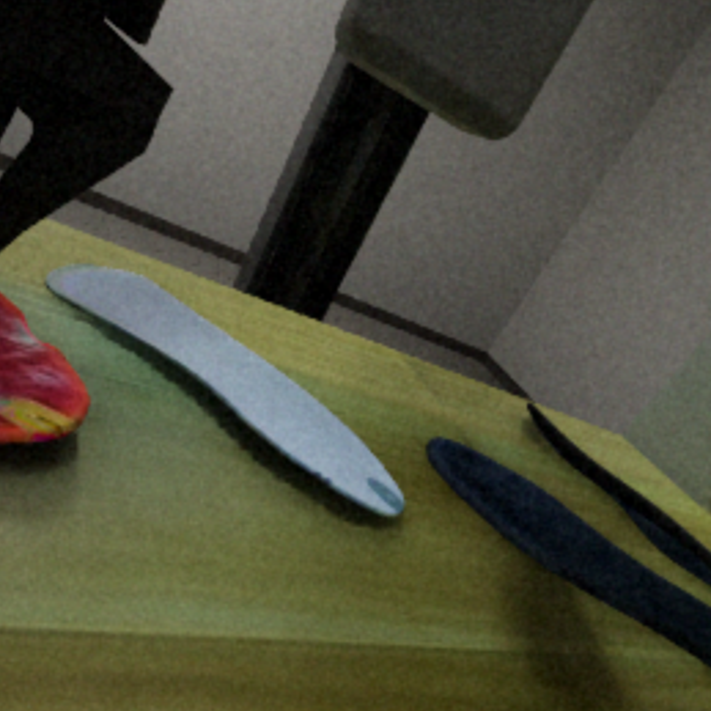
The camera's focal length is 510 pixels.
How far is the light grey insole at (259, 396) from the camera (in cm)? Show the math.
True size: about 22.9 cm
Edges: (71, 265), (403, 498)
Size in the image = sqrt((403 - 71)^2 + (498 - 265)^2) = 406 px
Depth = focal length * true size / size in the image = 510 * 22.9 / 406 = 28.8 cm
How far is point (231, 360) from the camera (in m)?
0.28
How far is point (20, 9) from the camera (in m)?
0.10
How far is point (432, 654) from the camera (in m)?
0.19
